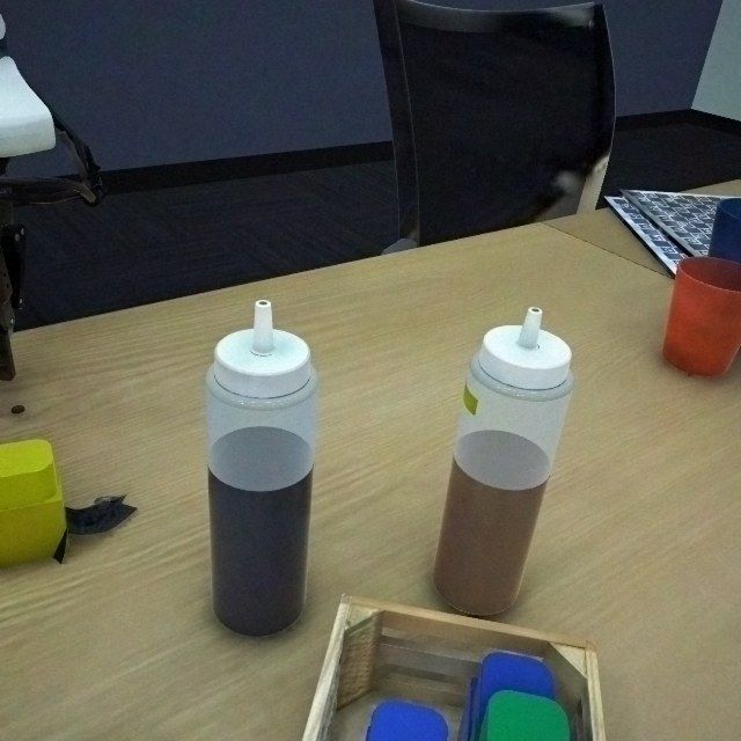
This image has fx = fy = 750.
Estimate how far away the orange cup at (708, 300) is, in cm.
68.0
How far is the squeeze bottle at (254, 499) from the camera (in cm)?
34.2
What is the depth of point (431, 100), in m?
1.041
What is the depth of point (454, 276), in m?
0.792
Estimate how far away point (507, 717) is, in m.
0.259
